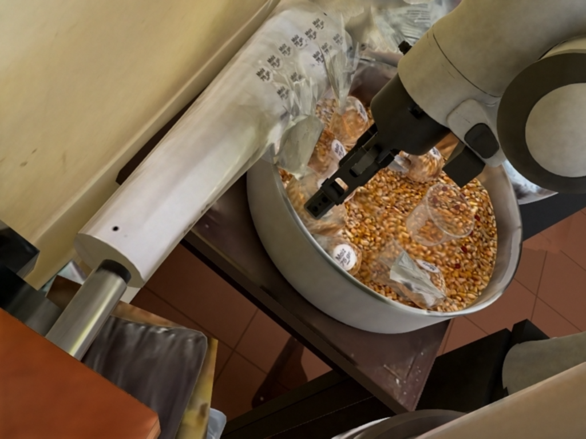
- Of the two, the round metal bowl near (376,309) and the spot at (215,402), which is closest to the camera?
= round metal bowl near (376,309)
- Is the filled kernel bag near (412,279) further back in the scene than the clear plastic cup near (454,214)? Write 1 for yes and 0 for no.
= 0
- I wonder if the spot at (557,400) is further away from the camera than the spot at (197,361). Write 1 for yes and 0 for no.
= 0
- Is the spot at (468,119) further away from the camera than the spot at (432,395)? Write 1 for yes and 0 for no.
= 0
- Quick one: depth of the spot at (107,212)? Use cm. Leave out the unit.
= 56.1
- Estimate, in the real 3D scene, the distance from the filled kernel bag near (412,279) to the round metal bowl near (376,309). Use cm. Leave out the unit.
= 5.6
